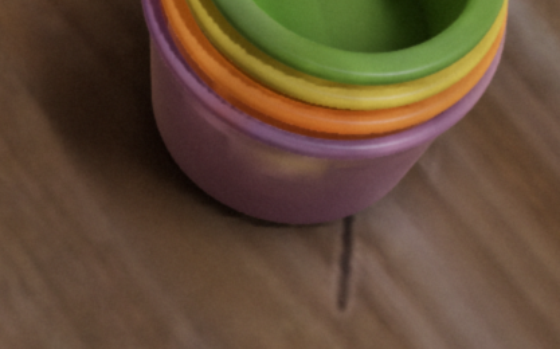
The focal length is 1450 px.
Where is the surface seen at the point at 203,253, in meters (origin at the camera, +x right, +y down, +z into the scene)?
(-0.013, 0.014, 0.256)

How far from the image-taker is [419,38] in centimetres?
25.0

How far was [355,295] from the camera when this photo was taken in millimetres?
257

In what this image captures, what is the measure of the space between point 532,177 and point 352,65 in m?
0.074

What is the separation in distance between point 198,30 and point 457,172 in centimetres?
7.1

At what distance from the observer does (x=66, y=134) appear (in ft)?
0.858

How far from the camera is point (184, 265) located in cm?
25.4

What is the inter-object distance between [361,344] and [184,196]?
4.1cm

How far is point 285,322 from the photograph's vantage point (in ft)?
0.828

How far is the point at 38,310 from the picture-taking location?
246 millimetres

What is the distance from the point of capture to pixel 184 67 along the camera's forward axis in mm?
223

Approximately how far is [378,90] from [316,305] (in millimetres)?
53

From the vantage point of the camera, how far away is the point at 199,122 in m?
0.233

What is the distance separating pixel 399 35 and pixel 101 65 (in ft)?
0.186

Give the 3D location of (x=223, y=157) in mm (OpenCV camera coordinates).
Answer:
(-9, -3, 238)

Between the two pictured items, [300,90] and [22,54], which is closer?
[300,90]

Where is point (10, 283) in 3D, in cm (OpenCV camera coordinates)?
(-4.5, 1.8, 24.7)

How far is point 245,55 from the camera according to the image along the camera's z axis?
0.215 m
